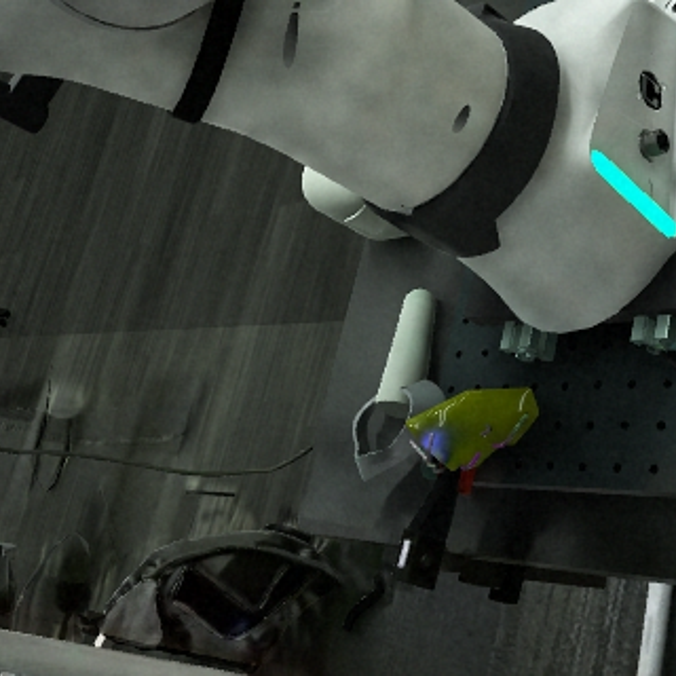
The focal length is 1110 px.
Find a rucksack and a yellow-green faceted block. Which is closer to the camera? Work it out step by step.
Rucksack: at (233, 607), depth ≈ 199.9 cm
Yellow-green faceted block: at (486, 429), depth ≈ 68.5 cm
Comparison: 68.5 < 199.9
Closer to the camera: yellow-green faceted block
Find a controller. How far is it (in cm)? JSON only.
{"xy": [400, 389], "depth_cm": 77.5}
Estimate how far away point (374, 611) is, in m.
1.964
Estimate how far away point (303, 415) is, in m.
2.315
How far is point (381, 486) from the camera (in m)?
0.800
